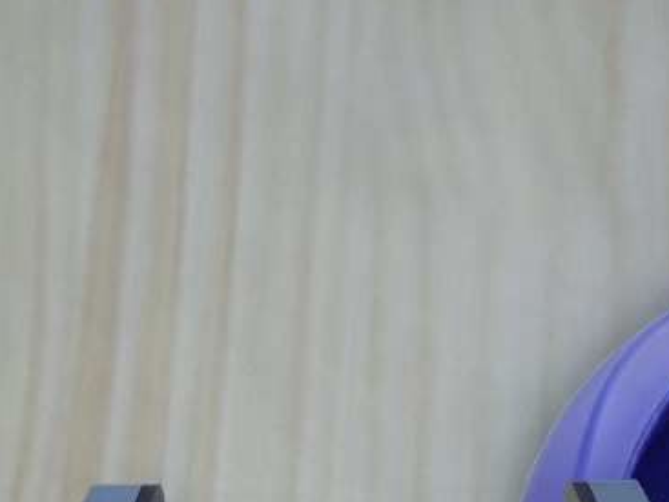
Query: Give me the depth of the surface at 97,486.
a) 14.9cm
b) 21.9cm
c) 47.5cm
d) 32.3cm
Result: a
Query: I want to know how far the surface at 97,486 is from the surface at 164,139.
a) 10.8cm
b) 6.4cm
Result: a
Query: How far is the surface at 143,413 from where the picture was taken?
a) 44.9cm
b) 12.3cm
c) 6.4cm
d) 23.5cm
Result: d
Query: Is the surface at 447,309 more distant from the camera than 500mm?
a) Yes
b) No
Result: b
